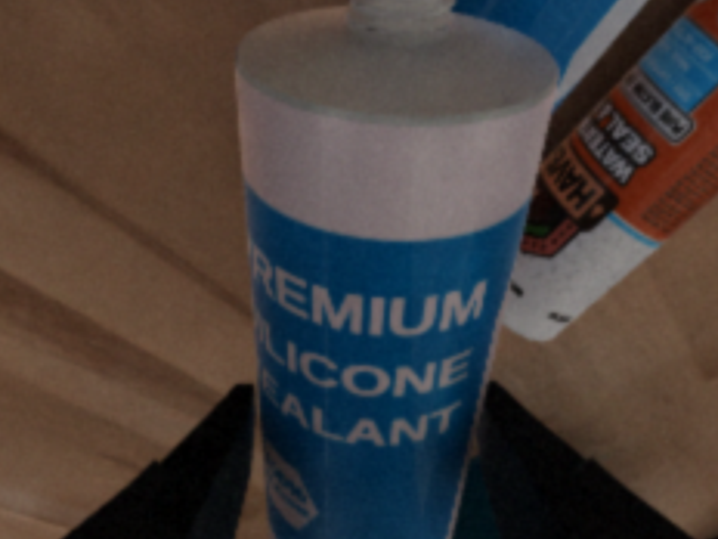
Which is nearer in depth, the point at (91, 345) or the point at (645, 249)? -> The point at (645, 249).
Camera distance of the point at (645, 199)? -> 21.2 cm.
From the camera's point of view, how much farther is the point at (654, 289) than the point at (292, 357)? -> 20.7 cm.
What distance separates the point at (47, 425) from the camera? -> 30.2 cm.
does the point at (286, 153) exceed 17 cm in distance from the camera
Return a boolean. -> False
